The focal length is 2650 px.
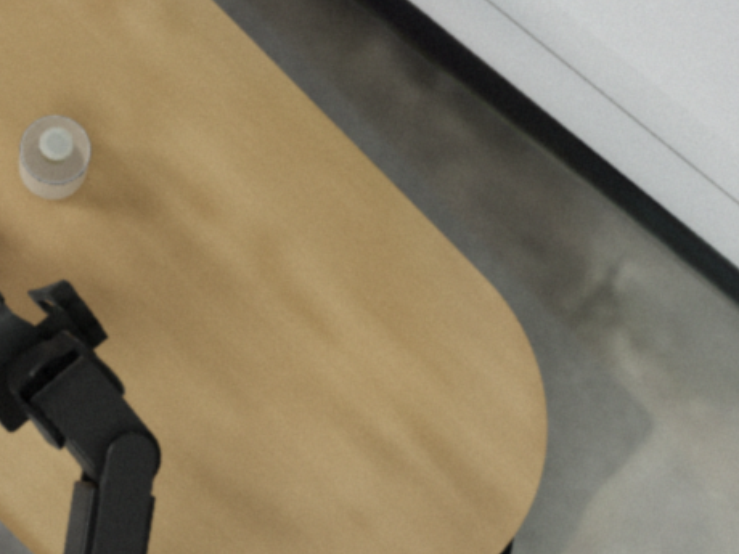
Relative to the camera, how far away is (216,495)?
8.493 feet

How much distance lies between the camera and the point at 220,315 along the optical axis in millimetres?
2623

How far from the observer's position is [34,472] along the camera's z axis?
2.566 metres

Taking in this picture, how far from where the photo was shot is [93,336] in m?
2.326

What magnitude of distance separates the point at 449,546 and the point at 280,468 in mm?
184

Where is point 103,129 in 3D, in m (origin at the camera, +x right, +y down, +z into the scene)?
(-0.265, -0.147, 2.641)

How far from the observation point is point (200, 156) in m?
2.651

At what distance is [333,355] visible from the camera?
8.639 feet

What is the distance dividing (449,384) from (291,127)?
0.303 meters

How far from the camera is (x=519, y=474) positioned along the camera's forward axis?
2.639 m

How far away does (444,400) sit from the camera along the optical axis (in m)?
2.642

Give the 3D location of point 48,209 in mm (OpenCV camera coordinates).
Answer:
(-317, -67, 2617)

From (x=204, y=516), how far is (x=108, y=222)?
1.005ft

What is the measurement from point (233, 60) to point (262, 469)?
0.416 m
